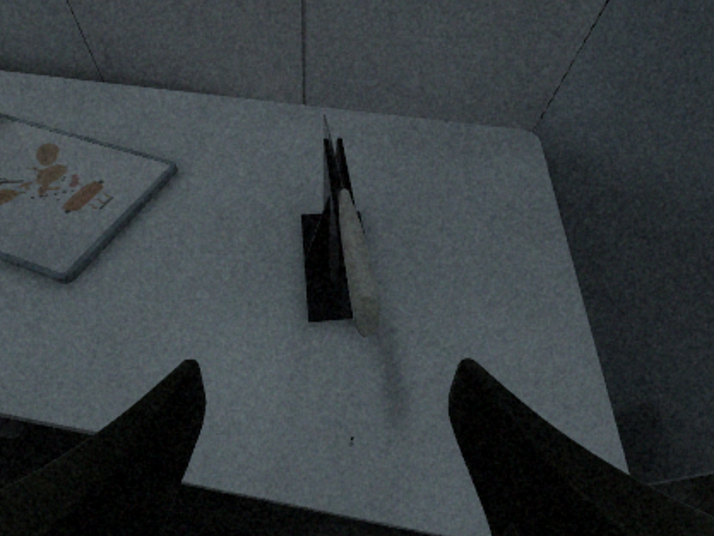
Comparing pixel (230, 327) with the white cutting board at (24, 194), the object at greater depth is the white cutting board at (24, 194).
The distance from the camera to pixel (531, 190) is 559 millimeters.
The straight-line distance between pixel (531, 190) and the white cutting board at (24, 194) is 701 millimeters.
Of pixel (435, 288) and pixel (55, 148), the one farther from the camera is pixel (55, 148).
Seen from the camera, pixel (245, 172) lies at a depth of 544 millimeters.
